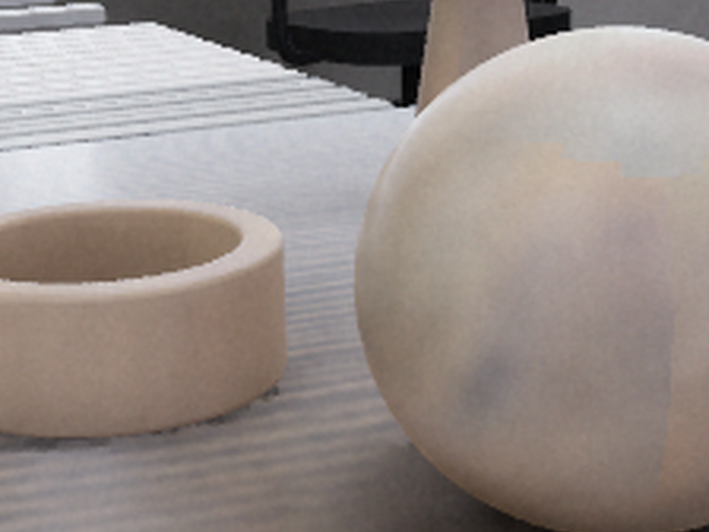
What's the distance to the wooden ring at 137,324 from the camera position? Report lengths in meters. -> Approx. 0.138m
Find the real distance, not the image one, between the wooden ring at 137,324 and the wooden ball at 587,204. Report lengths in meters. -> Approx. 0.053m
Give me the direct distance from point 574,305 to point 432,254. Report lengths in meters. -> Approx. 0.012m
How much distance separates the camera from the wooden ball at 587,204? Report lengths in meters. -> Approx. 0.101m
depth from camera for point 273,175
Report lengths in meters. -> Approx. 0.256m
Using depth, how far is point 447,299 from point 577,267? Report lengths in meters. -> Approx. 0.010m
